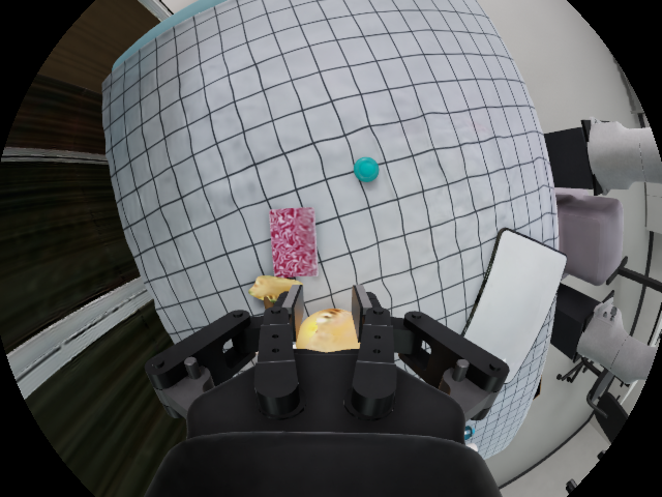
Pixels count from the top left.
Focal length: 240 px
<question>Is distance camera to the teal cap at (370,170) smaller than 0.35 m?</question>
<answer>yes</answer>
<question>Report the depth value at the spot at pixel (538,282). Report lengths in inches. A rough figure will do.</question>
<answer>12</answer>
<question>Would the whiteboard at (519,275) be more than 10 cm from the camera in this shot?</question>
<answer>yes</answer>
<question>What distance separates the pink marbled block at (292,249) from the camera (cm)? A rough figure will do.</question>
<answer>29</answer>
